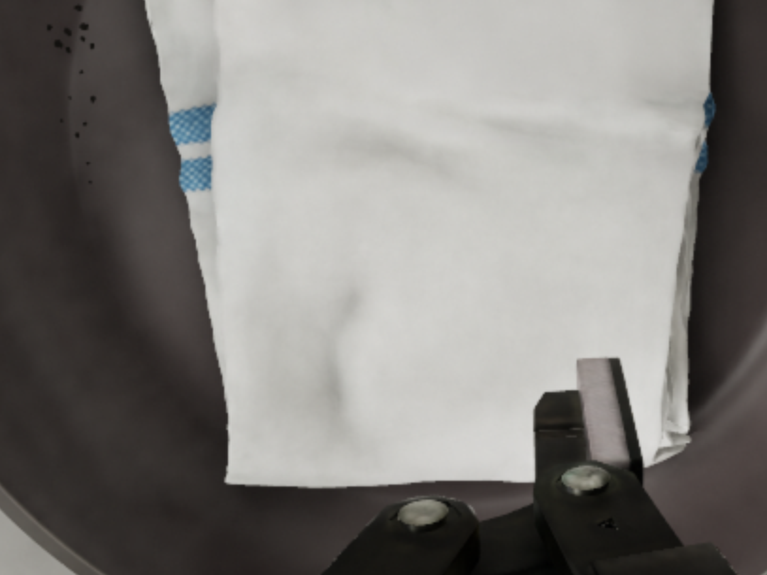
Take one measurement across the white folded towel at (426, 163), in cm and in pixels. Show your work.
Real size ≈ 15.9 cm
Edge pixels: (180, 172), (706, 154)
Apparent size = √((706 - 180)² + (172 - 154)²) = 526 px
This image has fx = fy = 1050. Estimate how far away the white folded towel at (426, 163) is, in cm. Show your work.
Distance = focal length · real size / apparent size = 1050 · 15.9 / 526 = 31.7 cm
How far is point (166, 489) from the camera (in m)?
0.354
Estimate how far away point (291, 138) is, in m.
0.305
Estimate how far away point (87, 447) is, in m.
0.341
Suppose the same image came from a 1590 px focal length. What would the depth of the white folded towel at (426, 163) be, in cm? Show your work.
Distance = focal length · real size / apparent size = 1590 · 15.9 / 526 = 48.1 cm
